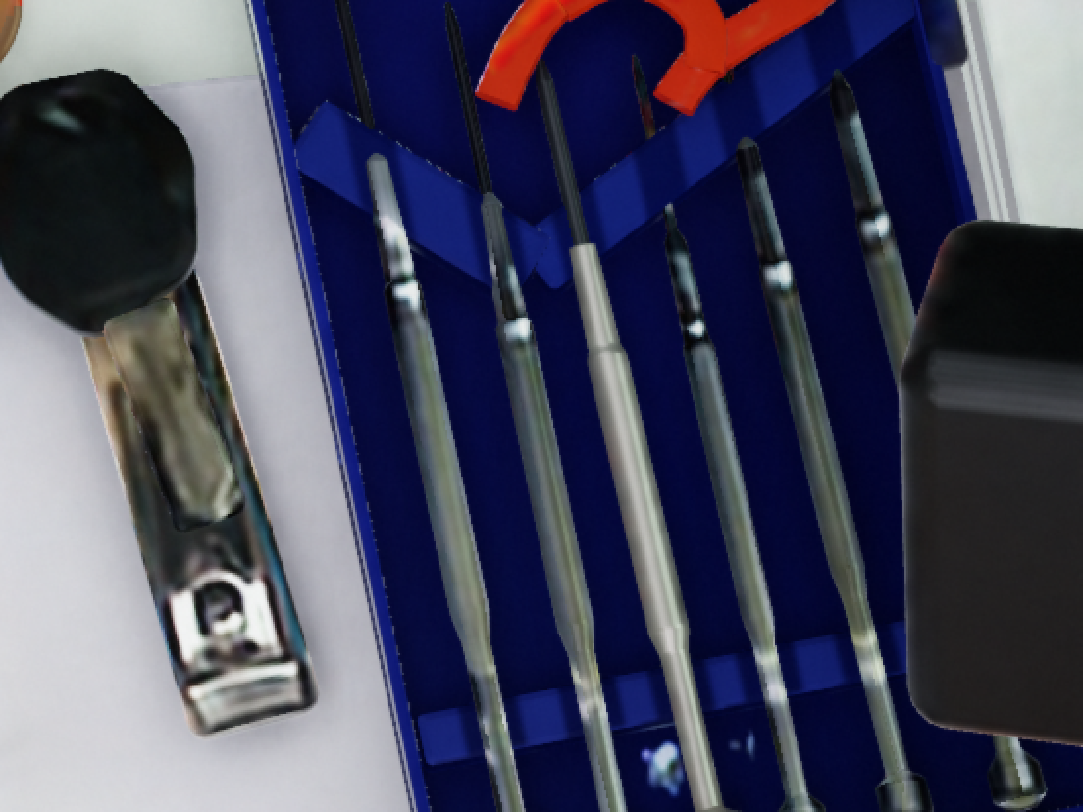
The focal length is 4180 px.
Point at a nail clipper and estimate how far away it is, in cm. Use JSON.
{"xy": [97, 250], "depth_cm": 41.7}
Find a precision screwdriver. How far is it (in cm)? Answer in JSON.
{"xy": [897, 320], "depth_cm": 42.2}
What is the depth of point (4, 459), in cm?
42.3
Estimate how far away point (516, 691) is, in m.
0.418
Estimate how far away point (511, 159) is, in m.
0.428
